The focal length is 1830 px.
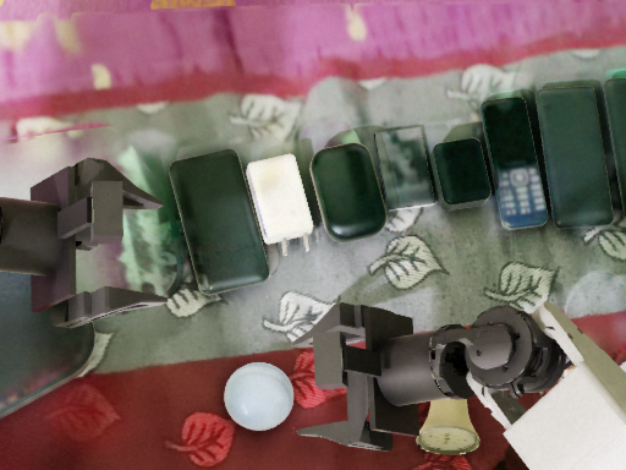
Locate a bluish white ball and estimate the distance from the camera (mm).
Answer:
(252, 403), 1590 mm

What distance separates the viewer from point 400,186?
1.690 meters

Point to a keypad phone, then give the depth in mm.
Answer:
(510, 154), 1701 mm

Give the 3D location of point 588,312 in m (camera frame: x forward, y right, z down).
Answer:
(1.683, 0.253, 0.071)

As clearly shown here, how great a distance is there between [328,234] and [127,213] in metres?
0.183

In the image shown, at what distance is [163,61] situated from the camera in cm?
170.5

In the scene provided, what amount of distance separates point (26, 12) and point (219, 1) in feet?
0.592

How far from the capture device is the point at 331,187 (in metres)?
1.659

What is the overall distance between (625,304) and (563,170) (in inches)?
5.36

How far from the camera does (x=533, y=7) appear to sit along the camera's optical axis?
5.764 ft

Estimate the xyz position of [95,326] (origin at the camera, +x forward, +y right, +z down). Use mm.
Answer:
(1630, -193, 81)

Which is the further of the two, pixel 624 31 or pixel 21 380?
pixel 624 31

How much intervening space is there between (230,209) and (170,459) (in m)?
0.230

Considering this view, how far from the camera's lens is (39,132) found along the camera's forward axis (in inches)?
65.84

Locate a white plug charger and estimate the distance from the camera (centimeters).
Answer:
[268,184], 165.9 centimeters

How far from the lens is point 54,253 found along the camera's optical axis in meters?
1.407

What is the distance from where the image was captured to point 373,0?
1743mm

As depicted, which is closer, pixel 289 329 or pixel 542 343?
pixel 542 343

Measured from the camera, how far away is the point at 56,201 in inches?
56.27

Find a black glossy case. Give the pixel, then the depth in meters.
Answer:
(356, 184), 1.661 meters

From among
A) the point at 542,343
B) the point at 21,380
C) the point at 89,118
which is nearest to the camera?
the point at 542,343
